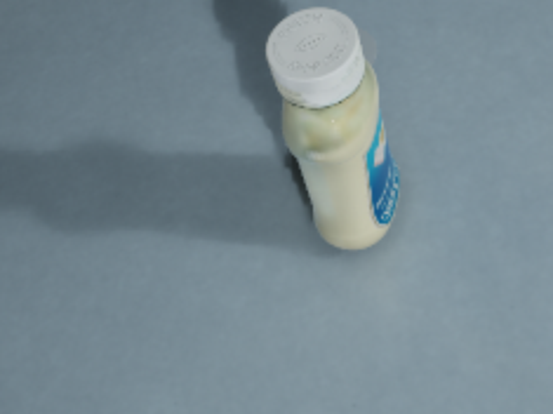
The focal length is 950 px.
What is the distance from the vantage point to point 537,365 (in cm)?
44.7

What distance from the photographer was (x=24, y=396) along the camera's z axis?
502 millimetres

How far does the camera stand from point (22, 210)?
0.566 m

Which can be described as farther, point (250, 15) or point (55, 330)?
point (250, 15)

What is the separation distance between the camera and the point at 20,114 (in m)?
0.606

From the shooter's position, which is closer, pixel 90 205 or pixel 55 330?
pixel 55 330

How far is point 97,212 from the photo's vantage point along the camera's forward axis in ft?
1.814

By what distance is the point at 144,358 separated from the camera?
1.632 feet

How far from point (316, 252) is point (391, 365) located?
0.253 feet

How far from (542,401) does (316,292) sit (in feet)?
0.417

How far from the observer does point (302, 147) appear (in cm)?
42.3

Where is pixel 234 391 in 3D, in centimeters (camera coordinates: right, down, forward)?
(-2.1, 9.3, 47.6)

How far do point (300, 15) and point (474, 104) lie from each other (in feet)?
0.527

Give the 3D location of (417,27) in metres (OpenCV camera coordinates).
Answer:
(0.086, -0.109, 0.571)

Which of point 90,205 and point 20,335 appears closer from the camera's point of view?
point 20,335

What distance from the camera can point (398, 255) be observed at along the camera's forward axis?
495 millimetres

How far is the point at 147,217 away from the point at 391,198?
14.4 centimetres

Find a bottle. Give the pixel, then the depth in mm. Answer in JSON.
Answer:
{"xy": [368, 177], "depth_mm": 452}
